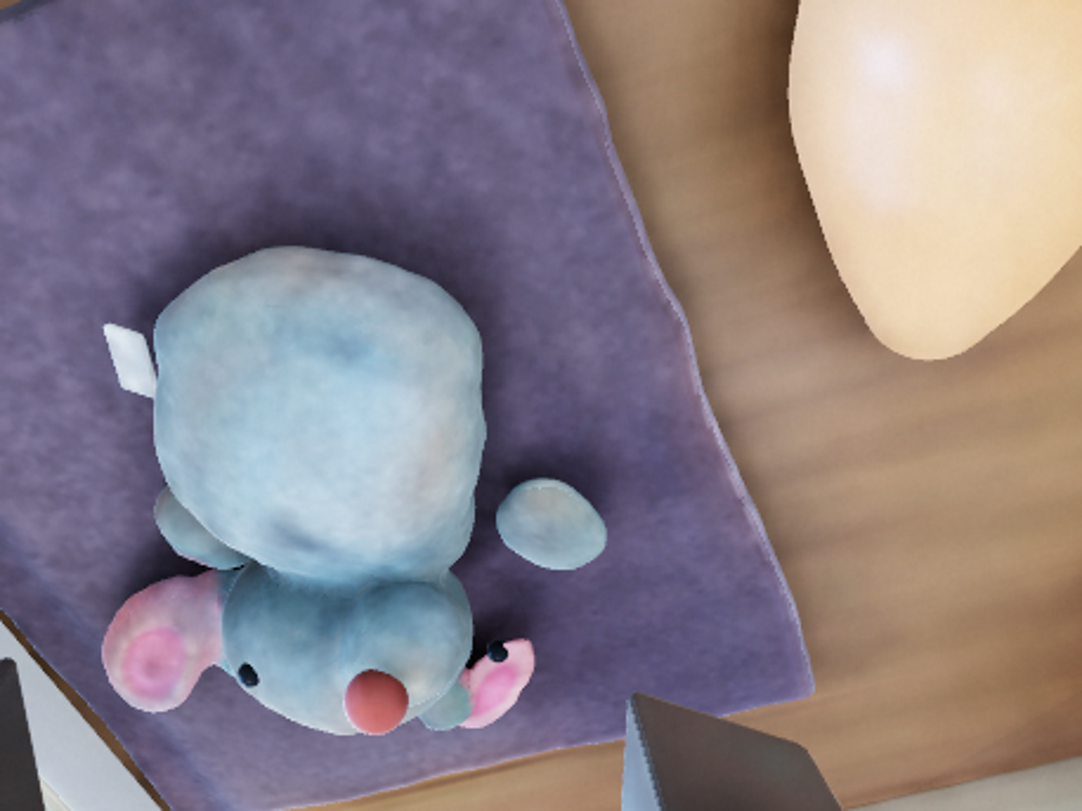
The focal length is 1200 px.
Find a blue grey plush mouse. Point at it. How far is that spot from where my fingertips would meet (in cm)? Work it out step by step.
Where the fingertips would meet: at (327, 772), depth ≈ 9.7 cm
Blue grey plush mouse: at (339, 528), depth ≈ 12.8 cm
Ahead = object depth - fingertip depth = 12.8 - 9.7 = 3.1 cm
Right of the fingertips ≈ -0.3 cm
Down from the fingertips ≈ -1.7 cm
Total distance = sqrt(ahead^2 + right^2 + down^2) = sqrt(3.1^2 + (-0.3)^2 + (-1.7)^2) = 3.5 cm
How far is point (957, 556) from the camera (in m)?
0.17
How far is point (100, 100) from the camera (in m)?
0.12
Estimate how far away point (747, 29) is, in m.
0.12
